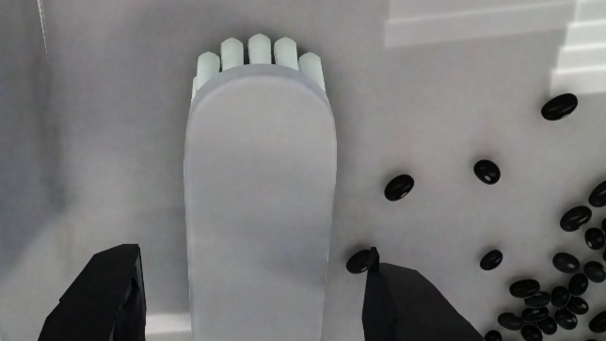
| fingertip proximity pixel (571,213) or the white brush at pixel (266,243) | The white brush at pixel (266,243). |
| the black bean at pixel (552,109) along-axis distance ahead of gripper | 3 centimetres. |
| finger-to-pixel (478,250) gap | 8 centimetres. |
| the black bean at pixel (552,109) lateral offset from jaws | Right by 8 centimetres. |
